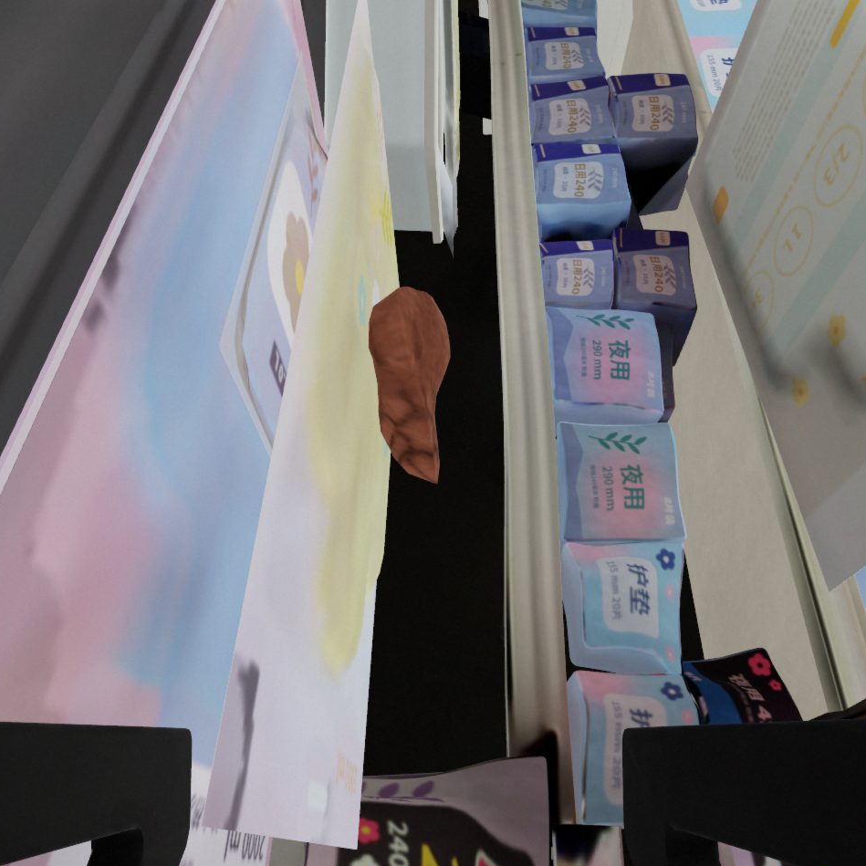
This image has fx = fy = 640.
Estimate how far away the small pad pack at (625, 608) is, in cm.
55.1
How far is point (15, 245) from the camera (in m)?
0.164
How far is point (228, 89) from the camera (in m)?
0.219
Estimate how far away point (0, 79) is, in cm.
21.1
